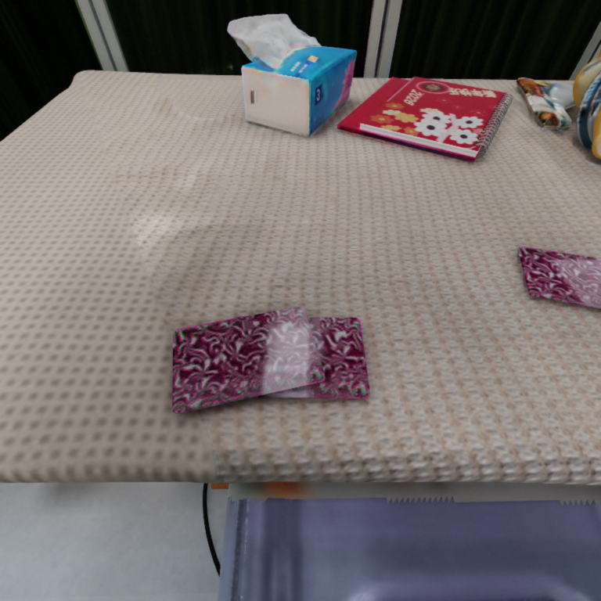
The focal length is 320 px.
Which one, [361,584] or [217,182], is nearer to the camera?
[217,182]

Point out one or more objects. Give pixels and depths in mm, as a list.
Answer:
- snack packet [537,94]: 460 mm
- red spiral calendar notebook [404,119]: 404 mm

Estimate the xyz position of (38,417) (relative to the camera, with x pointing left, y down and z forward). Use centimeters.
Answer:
(14.5, 6.5, 18.0)

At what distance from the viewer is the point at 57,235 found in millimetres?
278

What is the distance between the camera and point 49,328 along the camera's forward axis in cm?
21.7

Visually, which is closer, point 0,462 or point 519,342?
point 0,462

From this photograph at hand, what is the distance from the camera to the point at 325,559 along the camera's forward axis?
42.0 cm

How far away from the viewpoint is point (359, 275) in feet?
0.82

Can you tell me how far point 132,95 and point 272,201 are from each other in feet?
1.14

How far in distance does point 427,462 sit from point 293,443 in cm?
7.0

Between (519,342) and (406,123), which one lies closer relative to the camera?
(519,342)

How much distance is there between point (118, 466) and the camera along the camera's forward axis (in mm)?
166

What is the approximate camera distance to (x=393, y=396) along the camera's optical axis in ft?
0.62

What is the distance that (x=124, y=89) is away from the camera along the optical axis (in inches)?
19.42

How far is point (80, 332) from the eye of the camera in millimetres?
215

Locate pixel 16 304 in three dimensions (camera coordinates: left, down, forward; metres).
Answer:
(0.202, 0.002, 0.230)

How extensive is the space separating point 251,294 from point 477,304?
0.16 meters

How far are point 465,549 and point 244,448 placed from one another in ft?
1.43
